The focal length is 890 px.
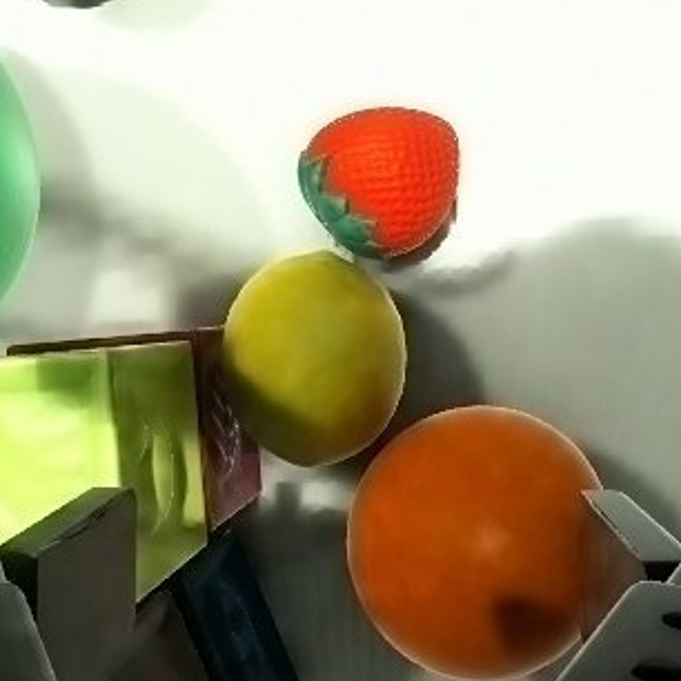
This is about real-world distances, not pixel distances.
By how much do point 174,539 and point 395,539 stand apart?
5.4cm

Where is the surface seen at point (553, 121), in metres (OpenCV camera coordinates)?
(0.067, -0.069, 0.272)

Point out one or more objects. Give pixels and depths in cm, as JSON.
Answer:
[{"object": "small red fruit", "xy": [381, 165], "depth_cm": 24.0}, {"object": "yellow toy lemon", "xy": [323, 392], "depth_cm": 23.4}, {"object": "orange fruit", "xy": [497, 601], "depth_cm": 21.0}]

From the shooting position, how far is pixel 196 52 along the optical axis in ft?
0.951

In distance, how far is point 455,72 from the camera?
0.907 ft

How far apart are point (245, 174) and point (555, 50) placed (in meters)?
0.107

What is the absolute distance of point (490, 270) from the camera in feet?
0.910

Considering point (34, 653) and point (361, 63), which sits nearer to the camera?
point (34, 653)

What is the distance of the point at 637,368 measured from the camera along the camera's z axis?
27.1 cm

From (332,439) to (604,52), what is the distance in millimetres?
147

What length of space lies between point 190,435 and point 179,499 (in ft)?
0.054

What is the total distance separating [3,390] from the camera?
0.192 meters

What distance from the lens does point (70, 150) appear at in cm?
29.8

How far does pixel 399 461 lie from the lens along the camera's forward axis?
0.231m

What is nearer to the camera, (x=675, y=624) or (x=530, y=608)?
(x=675, y=624)

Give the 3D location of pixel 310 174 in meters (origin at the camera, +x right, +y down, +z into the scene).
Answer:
(-0.008, -0.047, 0.247)

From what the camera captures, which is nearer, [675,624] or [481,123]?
[675,624]

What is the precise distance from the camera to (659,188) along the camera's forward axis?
0.878 feet
